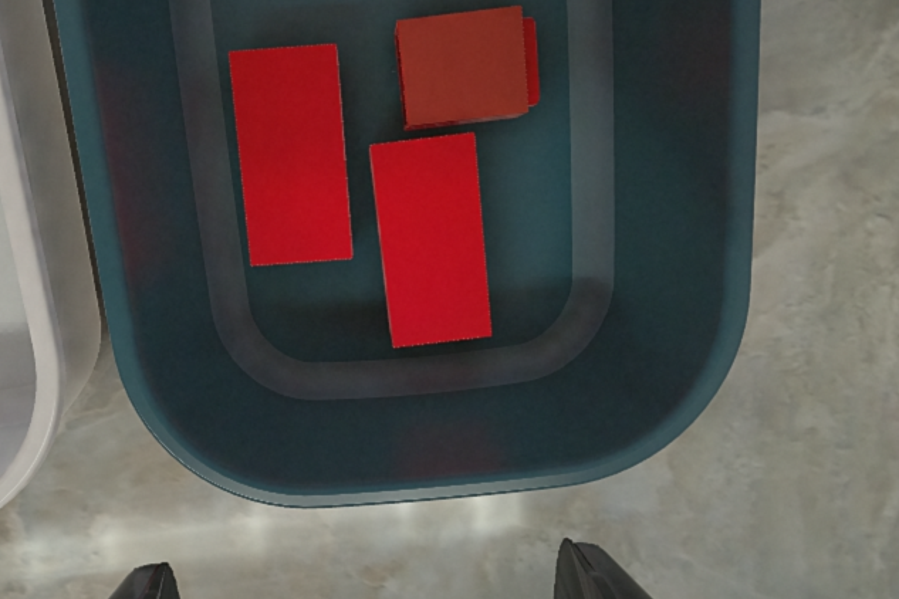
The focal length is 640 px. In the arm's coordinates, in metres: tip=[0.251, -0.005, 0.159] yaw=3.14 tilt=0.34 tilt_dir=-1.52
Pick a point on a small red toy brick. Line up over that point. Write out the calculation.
Small red toy brick: at (486, 67)
Where the gripper would land: (362, 355)
Gap right in the picture ~ 0.042 m
Gap up in the picture ~ 0.095 m
Picture right, in the arm's axes = (cos(yaw), sin(yaw)) = (cos(3.14), sin(3.14)) = (-1.000, 0.002)
Picture up, in the arm's axes = (-sin(yaw), cos(yaw)) = (-0.002, -1.000)
Move = gap right * picture right + gap up * picture up = 0.042 * (-1.000, 0.002) + 0.095 * (-0.002, -1.000) = (-0.042, -0.095) m
Target = tip + move = (0.251, -0.005) + (-0.042, -0.095) = (0.209, -0.100) m
Length of the move = sqrt((-0.042)**2 + (-0.095)**2) = 0.104 m
Lined up to begin with (within 0.02 m)? 0.104 >= 0.02, so no
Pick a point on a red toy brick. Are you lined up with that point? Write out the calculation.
Red toy brick: at (307, 151)
Where the gripper would land: (362, 355)
Gap right in the picture ~ -0.014 m
Gap up in the picture ~ 0.071 m
Picture right, in the arm's axes = (cos(yaw), sin(yaw)) = (cos(3.14), sin(3.14)) = (-1.000, 0.002)
Picture up, in the arm's axes = (-sin(yaw), cos(yaw)) = (-0.002, -1.000)
Move = gap right * picture right + gap up * picture up = -0.014 * (-1.000, 0.002) + 0.071 * (-0.002, -1.000) = (0.014, -0.071) m
Target = tip + move = (0.251, -0.005) + (0.014, -0.071) = (0.265, -0.076) m
Length of the move = sqrt(0.014**2 + (-0.071)**2) = 0.072 m
Lined up (within 0.02 m)? 0.072 >= 0.02, so no
